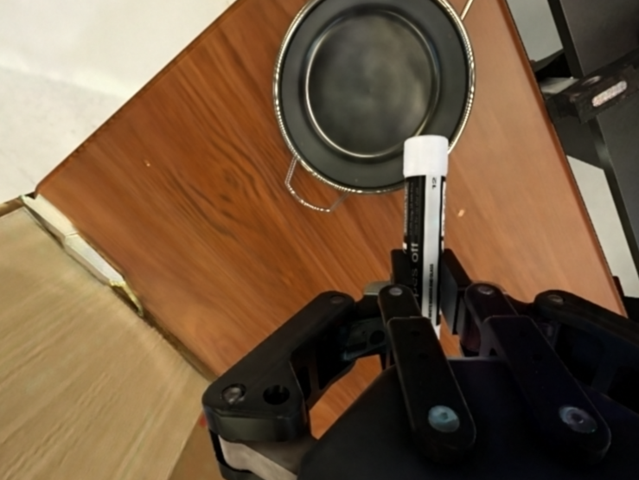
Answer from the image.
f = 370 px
estimated 3D distance, the point at 300,22 to the point at 248,407 (mm) ... 164
distance from camera to the silver metal container seen at 368,75 (mm) ... 239
the point at 614,452 observed depth (mm) ... 65
direct distance the silver metal container seen at 368,75–the point at 15,377 (mm) ... 292
distance the point at 545,71 to the point at 517,243 (mm) ... 137
depth at the point at 15,377 (mm) ... 239
